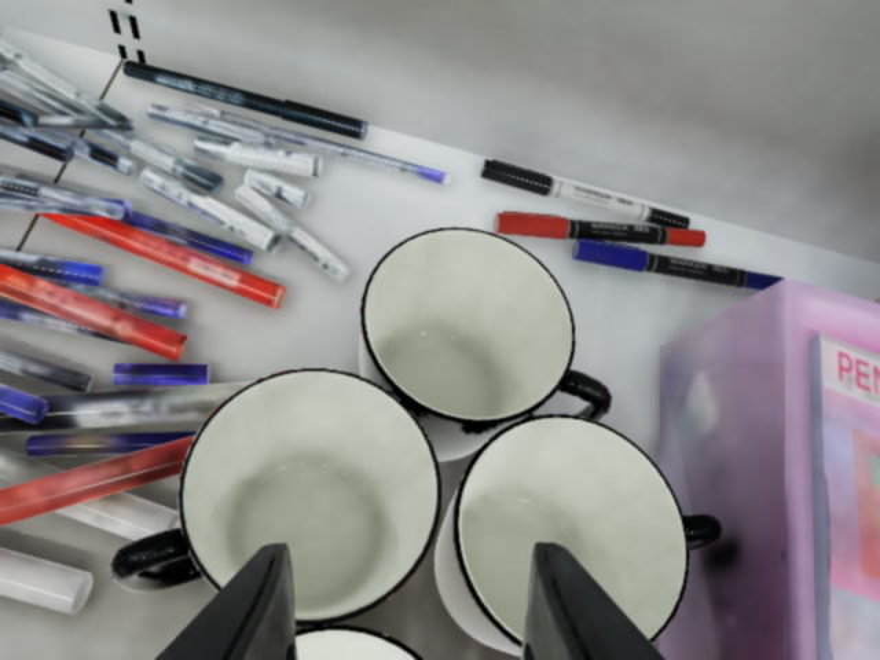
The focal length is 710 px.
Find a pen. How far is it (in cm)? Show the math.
Pixel: (289, 109)
Edges: (124, 65), (367, 132)
Span in pixels = sqrt((367 - 124)^2 + (132 - 65)^2) = 252 px
Real span: about 14.8 cm
Depth = focal length * real span / span in pixels = 710 * 14.8 / 252 = 41.7 cm
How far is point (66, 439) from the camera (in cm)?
32.4
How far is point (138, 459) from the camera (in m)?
0.305
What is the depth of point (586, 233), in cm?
43.7
